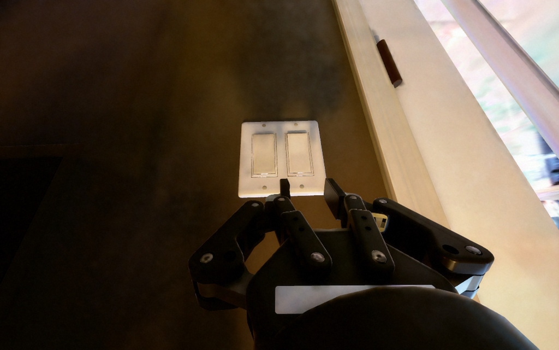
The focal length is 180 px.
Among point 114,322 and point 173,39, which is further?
point 173,39

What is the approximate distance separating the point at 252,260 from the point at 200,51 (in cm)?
36.8

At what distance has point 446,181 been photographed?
0.23 m

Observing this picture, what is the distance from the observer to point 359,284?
0.227ft

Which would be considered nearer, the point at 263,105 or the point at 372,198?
the point at 372,198

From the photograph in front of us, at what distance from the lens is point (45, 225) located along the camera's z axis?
0.21m

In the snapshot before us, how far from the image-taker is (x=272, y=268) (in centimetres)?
7.6

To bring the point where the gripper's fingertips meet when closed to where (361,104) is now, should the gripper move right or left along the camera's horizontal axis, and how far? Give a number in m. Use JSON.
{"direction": "right", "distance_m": 0.103}

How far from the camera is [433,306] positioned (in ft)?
0.12

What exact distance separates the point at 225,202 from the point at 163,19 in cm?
42.0

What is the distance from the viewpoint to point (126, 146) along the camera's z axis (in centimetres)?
25.1

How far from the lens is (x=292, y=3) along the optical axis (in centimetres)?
40.1

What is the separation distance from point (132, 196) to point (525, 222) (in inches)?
18.64

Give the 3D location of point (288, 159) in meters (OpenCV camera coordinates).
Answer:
(0.012, -0.020, 0.237)

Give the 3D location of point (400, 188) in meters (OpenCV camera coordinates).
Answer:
(0.143, 0.016, 0.214)

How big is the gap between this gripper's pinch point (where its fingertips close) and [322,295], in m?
0.11

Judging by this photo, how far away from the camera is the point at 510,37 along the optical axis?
36.0cm

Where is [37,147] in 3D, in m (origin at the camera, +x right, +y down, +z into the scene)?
(-0.332, -0.038, 0.248)

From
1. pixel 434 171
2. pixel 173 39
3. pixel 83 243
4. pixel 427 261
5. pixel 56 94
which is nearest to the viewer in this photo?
pixel 427 261

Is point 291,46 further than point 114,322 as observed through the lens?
Yes

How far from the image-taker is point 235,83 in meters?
0.30

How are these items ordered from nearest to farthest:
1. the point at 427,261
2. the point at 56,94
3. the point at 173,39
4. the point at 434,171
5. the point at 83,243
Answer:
1. the point at 427,261
2. the point at 83,243
3. the point at 434,171
4. the point at 56,94
5. the point at 173,39

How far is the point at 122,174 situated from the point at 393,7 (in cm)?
60.6

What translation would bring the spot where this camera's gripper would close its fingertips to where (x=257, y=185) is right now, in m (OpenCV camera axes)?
(-0.053, 0.001, 0.050)

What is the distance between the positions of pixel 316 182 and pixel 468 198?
19.0 cm

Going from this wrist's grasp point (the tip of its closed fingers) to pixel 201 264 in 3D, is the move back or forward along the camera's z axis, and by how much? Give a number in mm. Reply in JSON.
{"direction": "back", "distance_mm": 98}

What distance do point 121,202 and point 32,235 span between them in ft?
0.31
